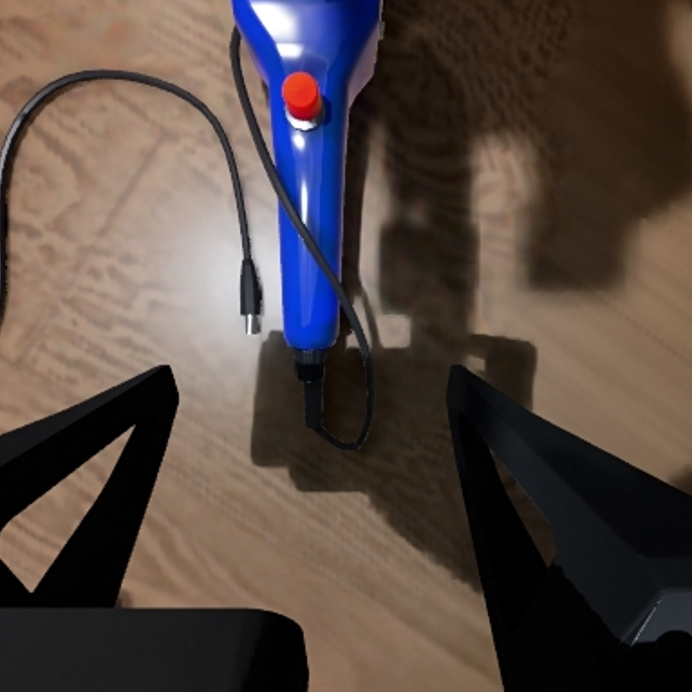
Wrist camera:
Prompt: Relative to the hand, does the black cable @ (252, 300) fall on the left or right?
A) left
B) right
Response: A

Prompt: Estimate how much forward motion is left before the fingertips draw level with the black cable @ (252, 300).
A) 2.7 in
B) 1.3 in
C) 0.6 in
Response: A

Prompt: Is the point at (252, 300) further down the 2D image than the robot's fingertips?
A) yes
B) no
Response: B

